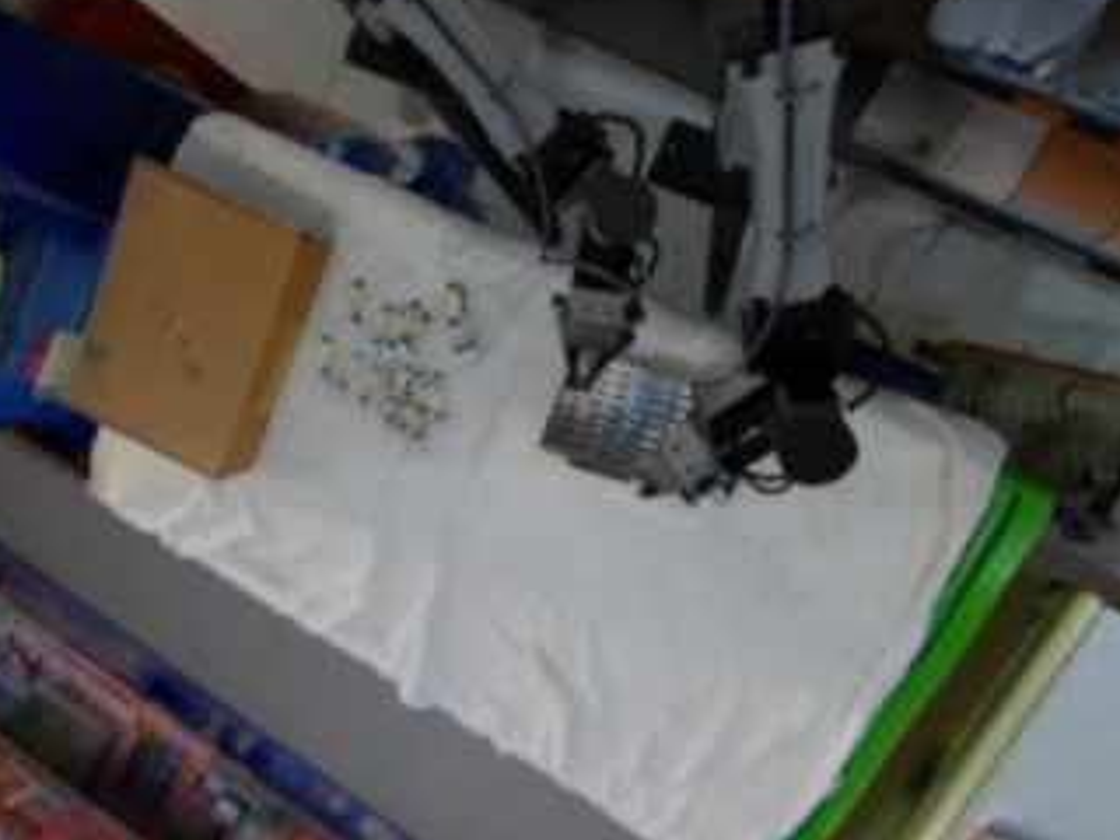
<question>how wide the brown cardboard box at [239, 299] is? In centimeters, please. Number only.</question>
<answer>27.5</answer>
